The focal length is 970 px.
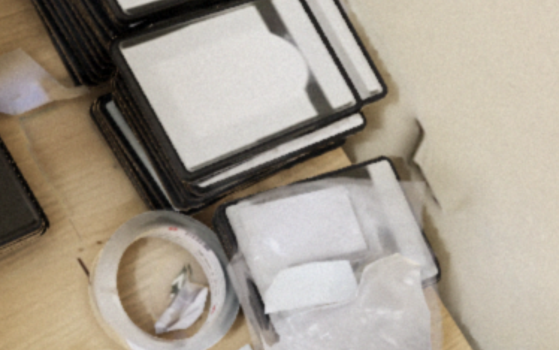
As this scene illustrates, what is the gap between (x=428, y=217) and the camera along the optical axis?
79.1cm

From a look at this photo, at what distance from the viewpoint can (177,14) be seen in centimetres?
67.2

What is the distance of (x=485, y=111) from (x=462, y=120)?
0.081 feet

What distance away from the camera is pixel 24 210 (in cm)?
62.7

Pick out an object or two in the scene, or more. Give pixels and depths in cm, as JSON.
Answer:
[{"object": "white faced case", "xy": [208, 93], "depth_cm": 63.0}, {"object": "clear plastic bag", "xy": [357, 295], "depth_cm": 61.5}]

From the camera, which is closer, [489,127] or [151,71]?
[151,71]

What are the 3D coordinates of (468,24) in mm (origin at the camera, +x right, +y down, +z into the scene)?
(131, -104, 674)

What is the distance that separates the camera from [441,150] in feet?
2.447

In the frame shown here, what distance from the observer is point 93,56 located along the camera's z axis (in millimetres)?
677

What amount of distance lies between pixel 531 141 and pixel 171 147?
0.252m

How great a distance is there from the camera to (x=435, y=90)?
0.725 meters

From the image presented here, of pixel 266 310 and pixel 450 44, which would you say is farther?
pixel 450 44

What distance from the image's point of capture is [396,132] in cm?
77.8

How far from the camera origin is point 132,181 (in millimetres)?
697

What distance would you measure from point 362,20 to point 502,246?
205 millimetres

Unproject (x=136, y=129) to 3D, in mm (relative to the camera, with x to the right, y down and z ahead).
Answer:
(-94, -30, 656)

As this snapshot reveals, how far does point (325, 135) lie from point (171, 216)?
12.1cm
